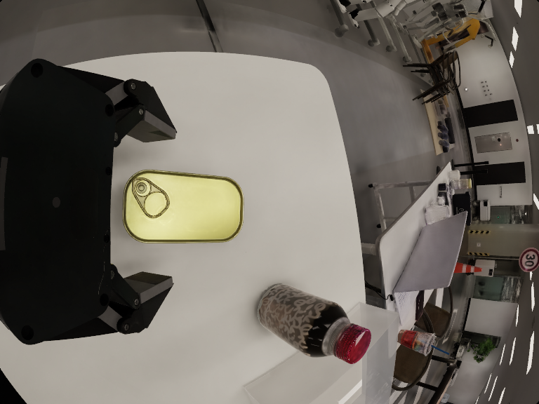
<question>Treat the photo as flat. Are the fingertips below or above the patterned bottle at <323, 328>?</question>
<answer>above</answer>
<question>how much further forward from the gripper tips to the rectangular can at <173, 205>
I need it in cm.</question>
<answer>1.5</answer>
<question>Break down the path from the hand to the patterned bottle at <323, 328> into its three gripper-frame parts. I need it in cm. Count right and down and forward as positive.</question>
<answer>[12.1, 11.3, 5.0]</answer>
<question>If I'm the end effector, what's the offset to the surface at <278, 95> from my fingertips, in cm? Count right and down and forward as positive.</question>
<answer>[7.2, -15.7, 14.1]</answer>
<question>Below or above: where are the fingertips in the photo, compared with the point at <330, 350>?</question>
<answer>above</answer>
